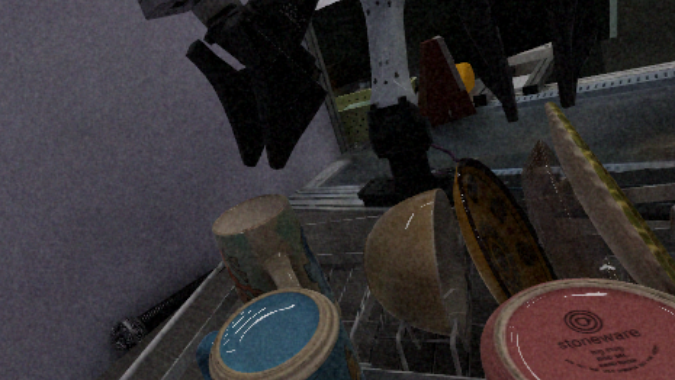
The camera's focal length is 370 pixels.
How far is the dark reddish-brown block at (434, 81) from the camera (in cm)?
91.8
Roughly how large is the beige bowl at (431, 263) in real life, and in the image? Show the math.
Real size ≈ 9.7 cm
Edge pixels: (402, 201), (424, 330)
Size in pixels = √((424 − 402)² + (330 − 201)²) = 131 px
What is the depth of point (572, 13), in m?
0.225
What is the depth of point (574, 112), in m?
0.711
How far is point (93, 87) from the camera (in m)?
0.550
